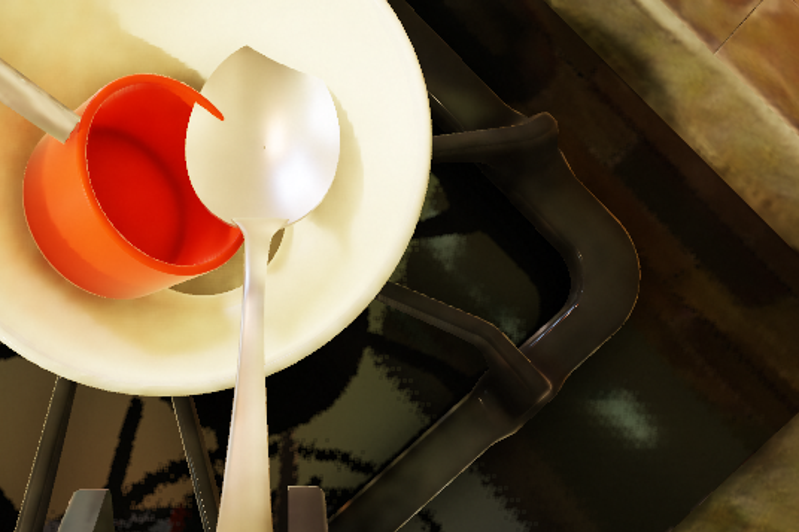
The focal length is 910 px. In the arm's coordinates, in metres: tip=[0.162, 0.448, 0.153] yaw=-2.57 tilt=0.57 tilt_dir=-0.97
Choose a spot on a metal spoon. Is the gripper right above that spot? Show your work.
Metal spoon: pixel (276, 124)
Spot straight below the gripper: (251, 505)
Gap right in the picture ≈ 0.012 m
Gap up in the picture ≈ 0.102 m
Picture right, in the arm's axes = (cos(yaw), sin(yaw)) = (cos(-2.57), sin(-2.57)) = (-0.841, -0.541)
Picture up, in the arm's axes = (-sin(yaw), cos(yaw)) = (0.541, -0.841)
Move = gap right × picture right + gap up × picture up = 0.012 × (-0.841, -0.541) + 0.102 × (0.541, -0.841) = (0.045, -0.092) m
New position = tip + move = (0.162, 0.448) + (0.045, -0.092) = (0.207, 0.356) m
Distance to move = √(0.045² + (-0.092)²) = 0.102 m
Lined up (within 0.02 m)? 0.102 ≥ 0.02, so no
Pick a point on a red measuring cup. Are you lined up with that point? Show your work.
Red measuring cup: pixel (145, 228)
Spot straight below the gripper: (251, 505)
Gap right in the picture ≈ -0.026 m
Gap up in the picture ≈ 0.078 m
Picture right, in the arm's axes = (cos(yaw), sin(yaw)) = (cos(-2.57), sin(-2.57)) = (-0.841, -0.541)
Picture up, in the arm's axes = (-sin(yaw), cos(yaw)) = (0.541, -0.841)
Move = gap right × picture right + gap up × picture up = -0.026 × (-0.841, -0.541) + 0.078 × (0.541, -0.841) = (0.064, -0.052) m
New position = tip + move = (0.162, 0.448) + (0.064, -0.052) = (0.226, 0.396) m
Distance to move = √(0.064² + (-0.052)²) = 0.082 m
Lined up (within 0.02 m)? 0.082 ≥ 0.02, so no
